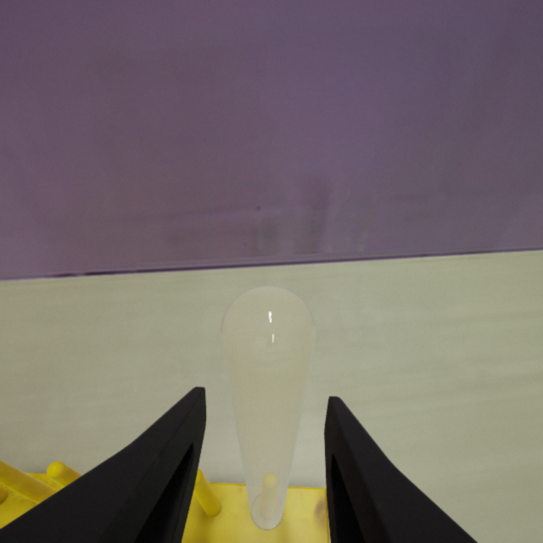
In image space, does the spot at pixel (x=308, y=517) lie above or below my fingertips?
below

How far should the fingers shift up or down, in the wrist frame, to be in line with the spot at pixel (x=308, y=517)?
down: 0.141 m

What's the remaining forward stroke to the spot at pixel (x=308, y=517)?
around 0.056 m

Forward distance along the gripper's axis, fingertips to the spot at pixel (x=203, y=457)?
around 0.092 m

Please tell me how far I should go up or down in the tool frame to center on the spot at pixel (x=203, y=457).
down: 0.140 m

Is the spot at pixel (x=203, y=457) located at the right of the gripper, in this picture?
no

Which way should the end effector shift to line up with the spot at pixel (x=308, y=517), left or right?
right

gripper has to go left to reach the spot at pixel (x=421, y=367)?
no

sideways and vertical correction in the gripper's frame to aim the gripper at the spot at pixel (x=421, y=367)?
right: 0.117 m and down: 0.115 m

